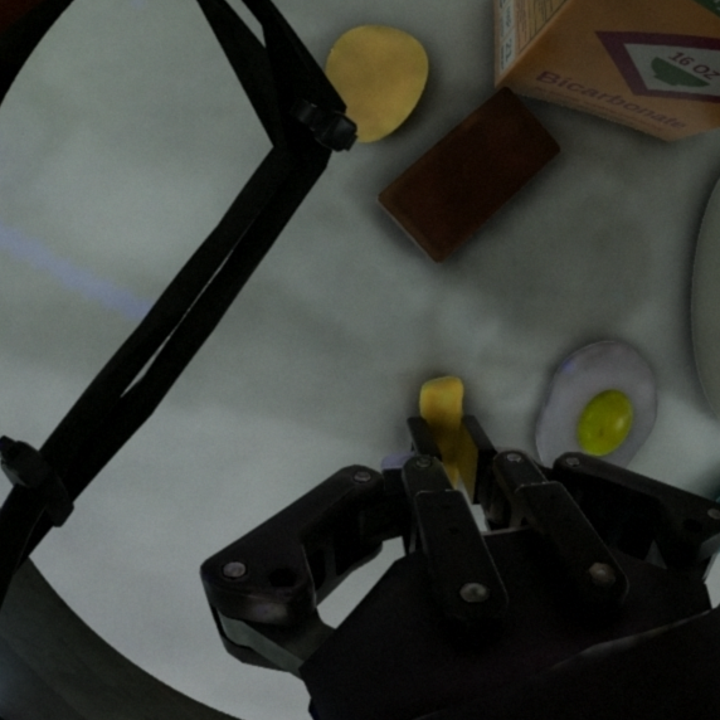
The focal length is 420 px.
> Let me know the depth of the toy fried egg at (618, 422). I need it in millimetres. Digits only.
156
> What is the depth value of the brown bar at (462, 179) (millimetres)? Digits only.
133
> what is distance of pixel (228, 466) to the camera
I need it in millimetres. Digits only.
172
